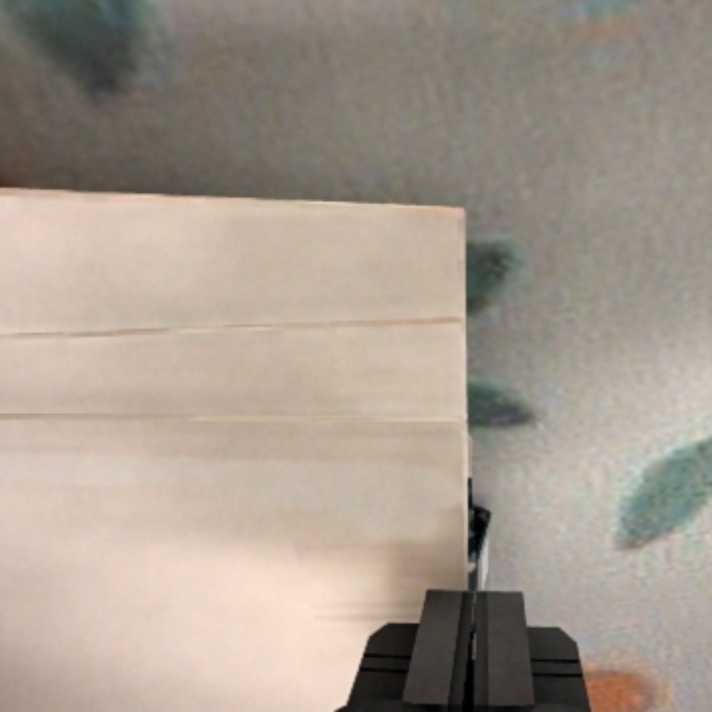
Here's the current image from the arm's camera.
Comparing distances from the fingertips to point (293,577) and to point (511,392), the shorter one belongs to point (293,577).
